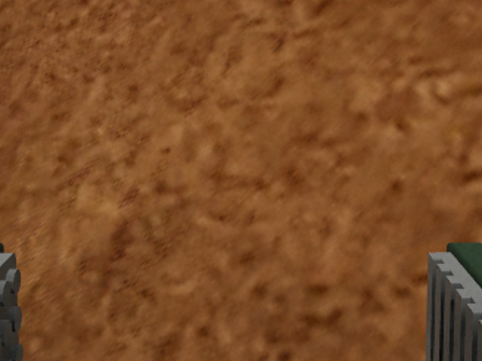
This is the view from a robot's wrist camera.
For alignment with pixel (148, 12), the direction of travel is left.
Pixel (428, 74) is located 3.2 inches from the end effector's fingertips.
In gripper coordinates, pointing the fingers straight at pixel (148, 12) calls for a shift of 1.0 inches to the left and 1.7 inches up.
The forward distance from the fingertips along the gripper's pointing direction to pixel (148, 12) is 4.6 inches.
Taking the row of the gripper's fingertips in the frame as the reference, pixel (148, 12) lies above it.
